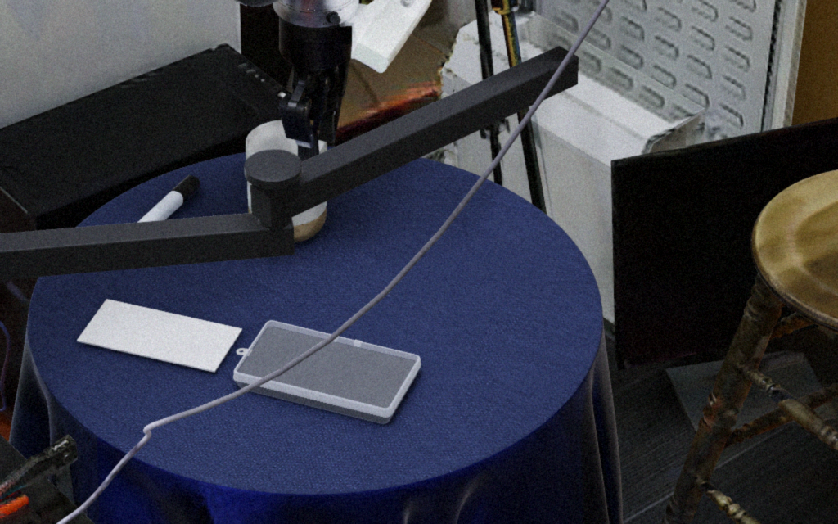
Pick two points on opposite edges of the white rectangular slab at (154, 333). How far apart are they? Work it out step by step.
Real size: about 15.4 cm
Edges: (90, 320), (228, 350)
Size in the image = sqrt((228 - 90)^2 + (350 - 320)^2) = 141 px
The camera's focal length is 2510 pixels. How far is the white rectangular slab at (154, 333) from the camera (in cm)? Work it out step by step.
Distance = focal length * real size / size in the image = 2510 * 15.4 / 141 = 274.1 cm
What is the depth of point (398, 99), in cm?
414.5
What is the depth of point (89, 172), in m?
3.34
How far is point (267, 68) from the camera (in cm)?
411.5
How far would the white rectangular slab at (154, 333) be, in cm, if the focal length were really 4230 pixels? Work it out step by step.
Distance = focal length * real size / size in the image = 4230 * 15.4 / 141 = 462.0 cm
